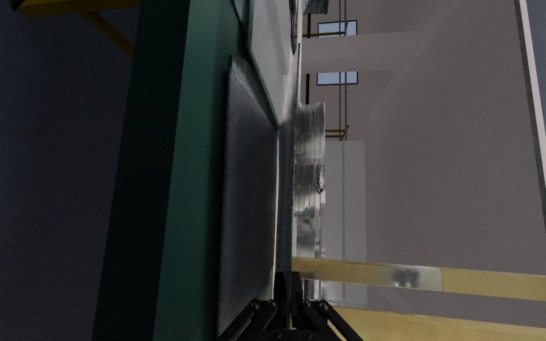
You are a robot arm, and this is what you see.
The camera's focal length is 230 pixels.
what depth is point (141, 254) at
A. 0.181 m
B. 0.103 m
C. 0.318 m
B
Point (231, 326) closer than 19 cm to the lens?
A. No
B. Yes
B
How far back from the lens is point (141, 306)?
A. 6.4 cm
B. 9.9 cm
B
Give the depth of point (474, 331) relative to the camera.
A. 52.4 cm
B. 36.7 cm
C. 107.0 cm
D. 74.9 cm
B
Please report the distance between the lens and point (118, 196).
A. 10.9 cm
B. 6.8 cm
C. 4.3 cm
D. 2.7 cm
A
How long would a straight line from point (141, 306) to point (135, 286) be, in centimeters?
0.9 cm
